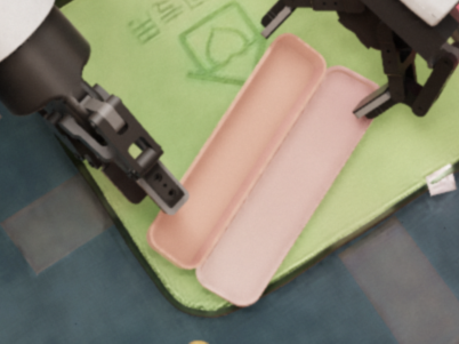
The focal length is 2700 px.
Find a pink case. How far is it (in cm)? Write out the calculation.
Pixel: (250, 174)
Endpoints: (196, 274), (330, 66)
Span in pixels = √((330 − 196)² + (274 − 66)²) = 247 px
Physical span ≈ 19.2 cm
Depth = focal length × physical span ÷ span in pixels = 2700 × 19.2 ÷ 247 = 209.9 cm
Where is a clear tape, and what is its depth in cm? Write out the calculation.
Pixel: (371, 258)
Endpoints: (381, 317), (439, 274)
Span in pixels = √((439 − 381)² + (317 − 274)²) = 72 px
Physical span ≈ 5.3 cm
Depth = focal length × physical span ÷ span in pixels = 2700 × 5.3 ÷ 72 = 198.8 cm
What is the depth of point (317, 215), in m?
1.99
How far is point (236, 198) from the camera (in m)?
2.00
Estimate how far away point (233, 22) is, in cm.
207.4
